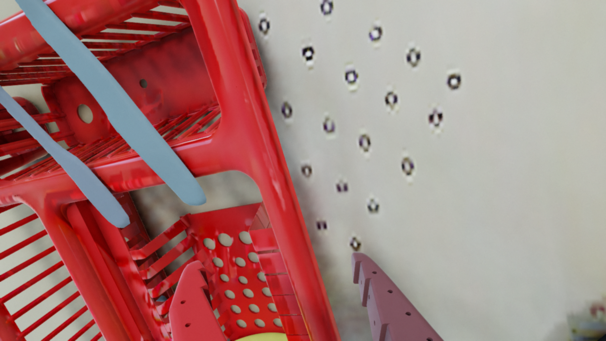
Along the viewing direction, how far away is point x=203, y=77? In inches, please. 8.4
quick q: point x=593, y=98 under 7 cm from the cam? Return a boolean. False
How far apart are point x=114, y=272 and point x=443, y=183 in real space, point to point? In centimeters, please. 20.9
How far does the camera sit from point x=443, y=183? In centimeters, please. 19.6
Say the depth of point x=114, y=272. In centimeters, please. 22.2
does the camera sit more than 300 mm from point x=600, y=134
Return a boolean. False
